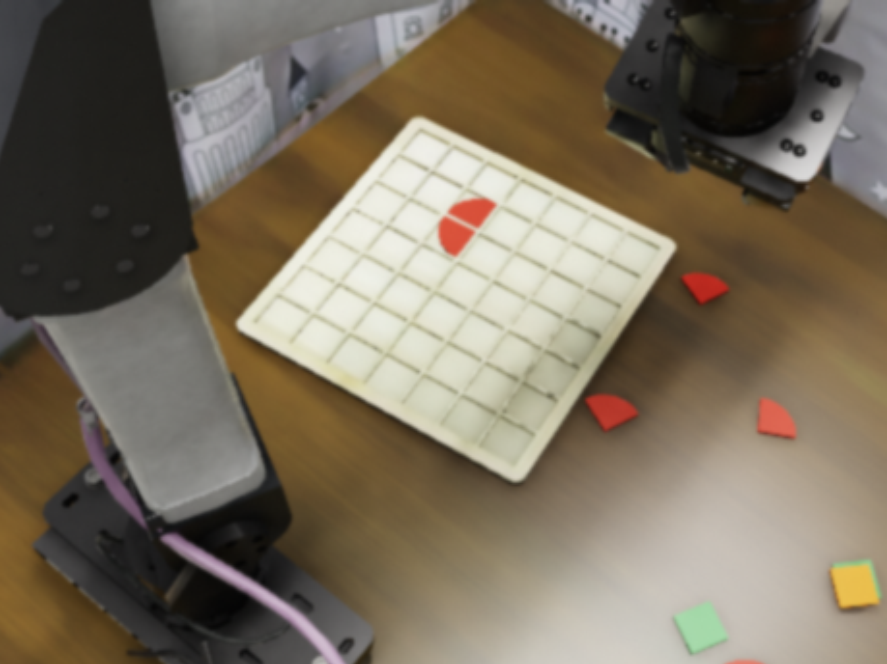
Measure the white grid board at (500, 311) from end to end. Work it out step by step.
Real size ≈ 21.9 cm
Edges: (327, 216), (598, 366)
Apparent size = √((598 - 327)² + (366 - 216)²) = 310 px
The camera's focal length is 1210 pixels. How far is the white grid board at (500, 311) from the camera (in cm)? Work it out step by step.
Distance from the camera = focal length · real size / apparent size = 1210 · 21.9 / 310 = 85.5 cm
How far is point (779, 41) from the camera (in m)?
0.461
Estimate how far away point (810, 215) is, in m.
0.884
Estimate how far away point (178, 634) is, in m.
0.662
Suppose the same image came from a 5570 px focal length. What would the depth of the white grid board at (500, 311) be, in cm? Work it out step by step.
Distance from the camera = focal length · real size / apparent size = 5570 · 21.9 / 310 = 393.5 cm
